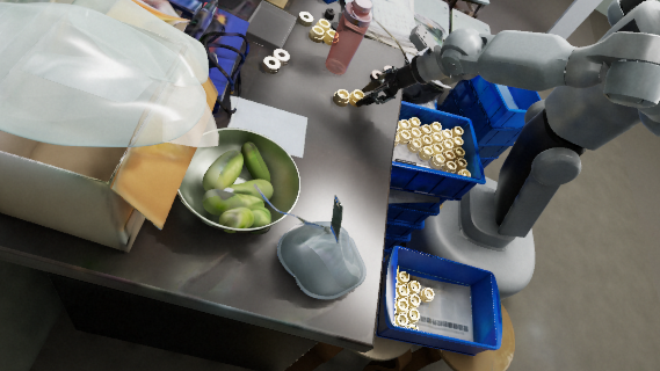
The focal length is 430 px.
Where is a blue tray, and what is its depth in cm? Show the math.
Location: (483, 310)
Endpoints: (433, 347), (450, 259)
Size in the image = sqrt((450 - 433)^2 + (347 - 259)^2) = 90 px
Actual size: about 25.1 cm
Depth = focal length * actual size / size in the image = 430 * 25.1 / 90 = 119.9 cm
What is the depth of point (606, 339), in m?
2.107
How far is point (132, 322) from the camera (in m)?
1.112
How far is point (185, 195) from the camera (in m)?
0.771
